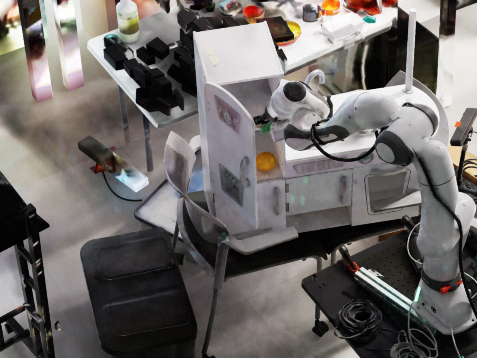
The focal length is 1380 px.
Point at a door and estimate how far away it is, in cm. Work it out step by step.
Pixel: (337, 182)
Endpoints: (285, 196), (351, 186)
Apparent span = √((351 - 285)² + (196 - 186)²) = 67 px
Actual span ≈ 24.0 cm
Distance from the camera = focal length · actual span / apparent span = 1380 · 24.0 / 67 = 494.3 cm
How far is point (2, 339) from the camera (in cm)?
495.7
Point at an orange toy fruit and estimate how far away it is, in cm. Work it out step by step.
Pixel: (267, 161)
Endpoints: (266, 151), (266, 170)
Apparent span = 170 - 151 = 19 px
Actual span ≈ 6.6 cm
Distance from the camera = focal length · actual span / apparent span = 1380 · 6.6 / 19 = 479.4 cm
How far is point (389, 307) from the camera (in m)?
4.430
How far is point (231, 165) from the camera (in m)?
4.574
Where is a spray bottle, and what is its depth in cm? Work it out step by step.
Pixel: (131, 15)
Endpoints: (117, 22), (138, 19)
Apparent span = √((138 - 117)² + (22 - 19)²) = 21 px
Actual span ≈ 8.5 cm
Distance from the camera = focal length · actual span / apparent span = 1380 · 8.5 / 21 = 558.6 cm
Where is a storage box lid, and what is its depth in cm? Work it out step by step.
Pixel: (149, 269)
Endpoints: (90, 301), (183, 280)
Apparent span = √((183 - 90)² + (301 - 280)²) = 95 px
Actual span ≈ 35.5 cm
Distance from the camera = focal length · actual span / apparent span = 1380 · 35.5 / 95 = 515.7 cm
